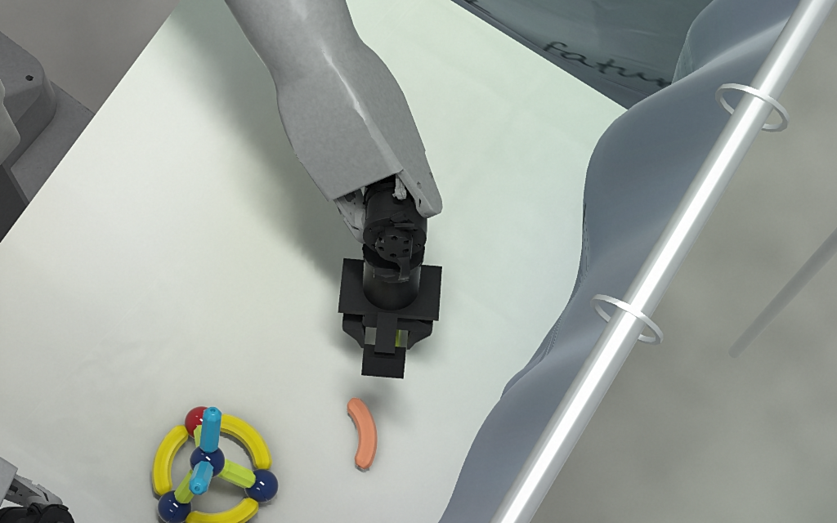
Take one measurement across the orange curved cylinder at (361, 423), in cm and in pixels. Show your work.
Physical size ≈ 7.3 cm
Endpoints: (358, 398), (368, 467)
Size in pixels = √((368 - 358)² + (467 - 398)²) = 70 px
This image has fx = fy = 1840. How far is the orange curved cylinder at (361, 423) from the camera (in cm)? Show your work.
Depth = focal length × physical size / size in pixels = 1840 × 7.3 / 70 = 191.9 cm
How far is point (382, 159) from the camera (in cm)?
172.1
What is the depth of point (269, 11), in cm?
169.6
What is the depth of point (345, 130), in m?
1.718
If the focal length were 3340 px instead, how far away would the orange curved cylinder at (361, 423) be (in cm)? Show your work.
Depth = focal length × physical size / size in pixels = 3340 × 7.3 / 70 = 348.3 cm
